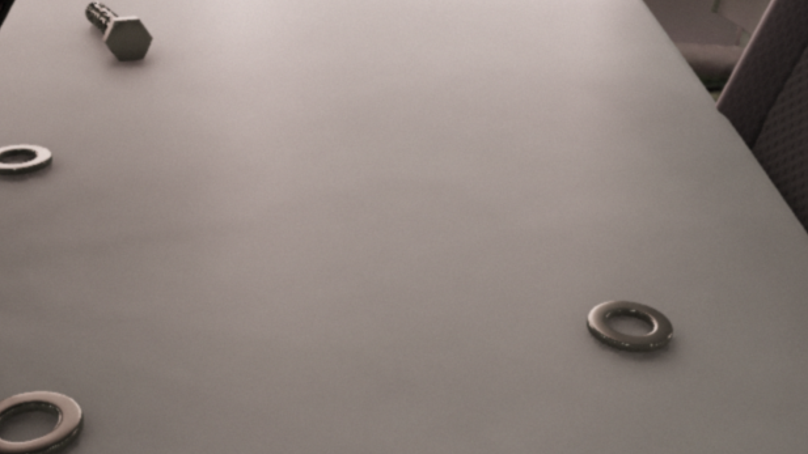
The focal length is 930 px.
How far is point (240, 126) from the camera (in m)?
0.317
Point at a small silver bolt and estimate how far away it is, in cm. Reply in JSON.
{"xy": [130, 37], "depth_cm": 36.6}
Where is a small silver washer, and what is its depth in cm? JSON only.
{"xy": [0, 411], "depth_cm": 17.5}
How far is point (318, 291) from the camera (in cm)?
22.5
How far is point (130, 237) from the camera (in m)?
0.243
